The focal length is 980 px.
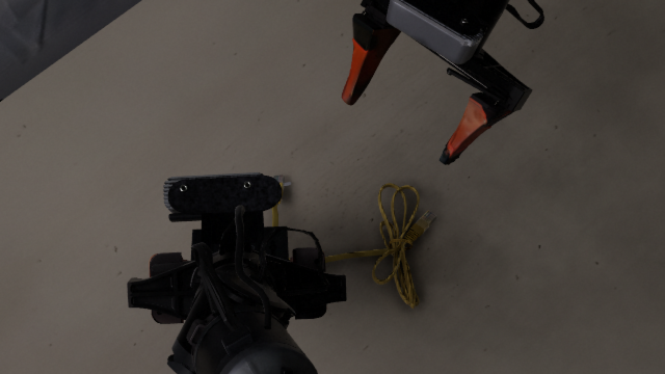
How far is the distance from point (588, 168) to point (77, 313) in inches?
20.45

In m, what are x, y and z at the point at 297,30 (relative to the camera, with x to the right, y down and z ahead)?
(-0.039, -0.174, 1.099)

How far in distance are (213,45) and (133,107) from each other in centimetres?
11.4

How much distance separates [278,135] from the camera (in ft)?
3.386

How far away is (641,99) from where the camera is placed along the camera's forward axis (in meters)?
1.001

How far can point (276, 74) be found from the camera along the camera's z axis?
3.517 feet

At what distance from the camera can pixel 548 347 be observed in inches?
34.80

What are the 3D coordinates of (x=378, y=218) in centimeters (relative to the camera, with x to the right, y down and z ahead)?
(4.5, 3.1, 96.9)

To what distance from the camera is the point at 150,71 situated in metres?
1.095

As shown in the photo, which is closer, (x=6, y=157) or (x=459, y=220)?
(x=459, y=220)

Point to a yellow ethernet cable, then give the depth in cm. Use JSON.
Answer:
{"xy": [396, 248], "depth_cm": 92.2}

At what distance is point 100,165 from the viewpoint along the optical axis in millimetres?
1040

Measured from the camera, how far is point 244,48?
1.095 meters

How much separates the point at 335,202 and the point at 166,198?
0.997 ft

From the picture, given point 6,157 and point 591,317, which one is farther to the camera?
point 6,157

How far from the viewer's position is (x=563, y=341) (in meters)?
0.885

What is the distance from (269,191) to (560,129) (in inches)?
15.92

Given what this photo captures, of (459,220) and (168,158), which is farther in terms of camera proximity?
(168,158)
